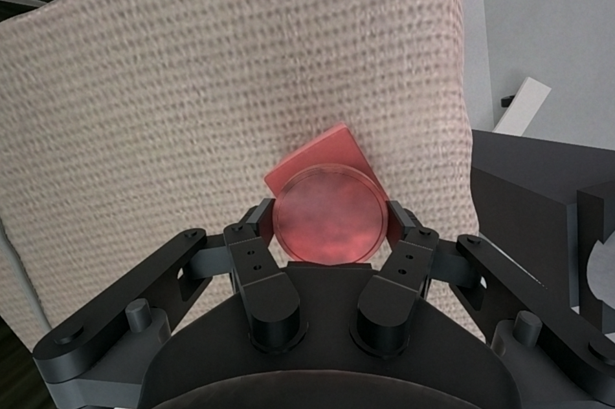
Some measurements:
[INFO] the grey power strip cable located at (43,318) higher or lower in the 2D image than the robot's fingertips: lower
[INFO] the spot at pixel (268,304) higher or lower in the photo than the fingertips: lower
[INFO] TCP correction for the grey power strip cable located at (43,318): left 37.5 centimeters / down 19.8 centimeters
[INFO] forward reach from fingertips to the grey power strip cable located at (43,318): 8.9 centimeters
